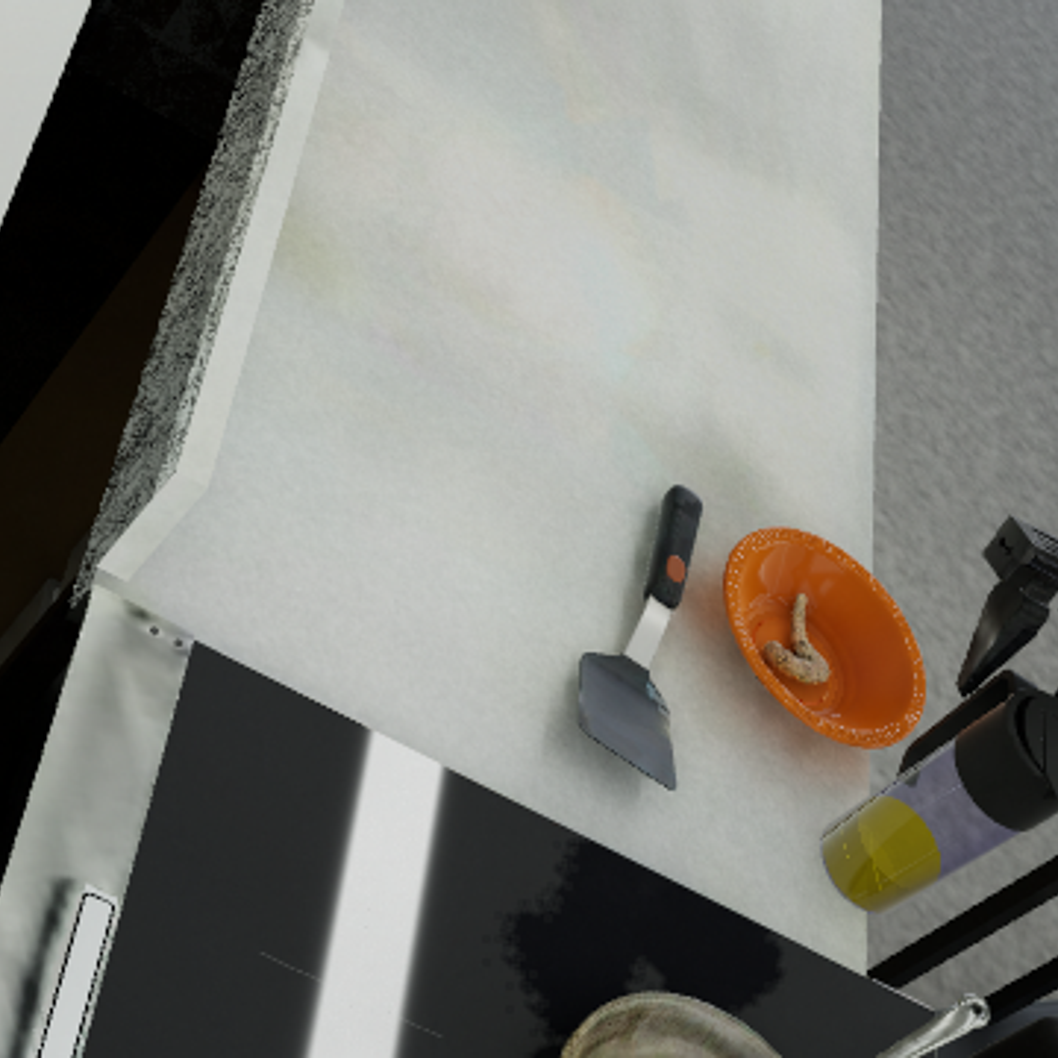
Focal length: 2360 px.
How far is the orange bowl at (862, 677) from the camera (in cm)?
157.6
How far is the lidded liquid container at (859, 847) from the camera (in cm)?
145.4
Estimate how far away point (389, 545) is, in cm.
147.9
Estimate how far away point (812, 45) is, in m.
2.09
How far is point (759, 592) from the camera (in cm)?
162.1
